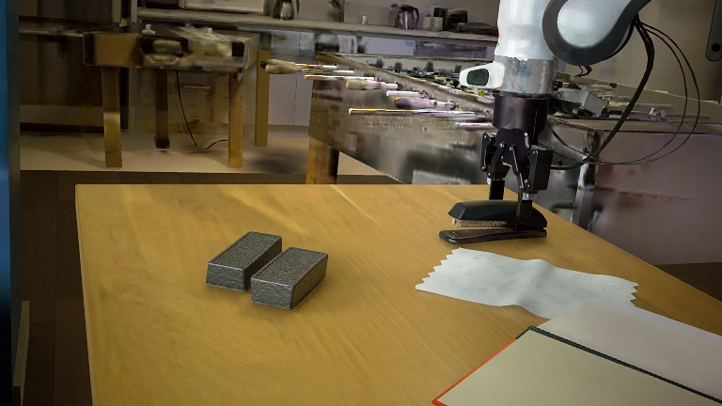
dist the white tissue at <572, 291> to the spot at <18, 216> (m)?
Answer: Around 1.634 metres.
dist the spot at <107, 397> to the spot at <509, 226> (m)?
Answer: Around 0.694 metres.
dist the spot at <597, 354> to the spot at <648, 240> (m)?
Answer: Around 1.322 metres.
dist the spot at <82, 213> to the spot at <651, 189> (m)?
Answer: Around 1.329 metres.
What distance is the white tissue at <572, 291> from the camera at (m)?
Answer: The depth is 1.011 metres.
Which of the spot at <509, 226> and the spot at <651, 189> is at the front, depth-wise?
Answer: I'd say the spot at <509, 226>.
Is the spot at <597, 354> more in the foreground than the spot at <648, 240>?
Answer: Yes.
